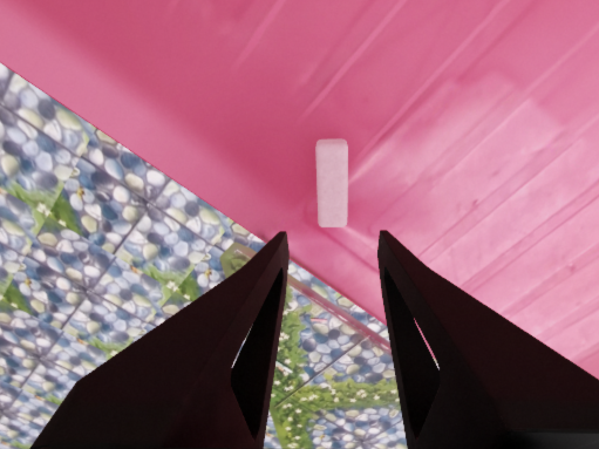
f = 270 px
Input: Lining up with the pale pink block seen at 333,165 — what's the left/right and up/down move for the gripper in millimetres?
Output: Right: 0 mm; up: 15 mm.
Input: What's the image-vertical offset of the surface at 331,144 from the gripper's line in the wrist camera in millimetres?
Output: Up: 26 mm.
Input: how far from the surface at 326,194 are the gripper tips right now
(Unit: millimetres)
Output: 39 mm.
Input: How far in front of the tool tip does the pale pink block seen at 333,165 sit along the gripper's axis, ignoring sideways offset in millimetres?
Output: 42 mm.
Input: How far forward is the surface at 331,144, measured from the fingertips along where the gripper points in millimetres?
Output: 44 mm.
